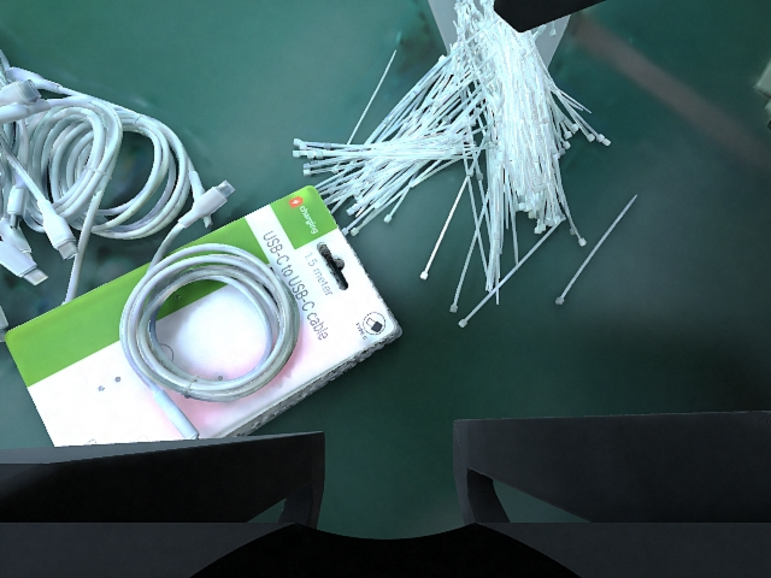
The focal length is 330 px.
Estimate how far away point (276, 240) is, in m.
0.193
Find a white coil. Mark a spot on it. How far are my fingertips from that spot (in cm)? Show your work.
Where the fingertips would meet: at (389, 451), depth ≈ 8.9 cm
White coil: at (165, 283), depth ≈ 17.1 cm
Forward = object depth - fingertip depth = 17.1 - 8.9 = 8.2 cm
Right of the fingertips ≈ -11.3 cm
Down from the fingertips ≈ -4.6 cm
Total distance = √(forward² + right² + down²) = √(8.2² + (-11.3)² + (-4.6)²) = 14.7 cm
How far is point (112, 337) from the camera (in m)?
0.177
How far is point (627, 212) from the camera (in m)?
0.244
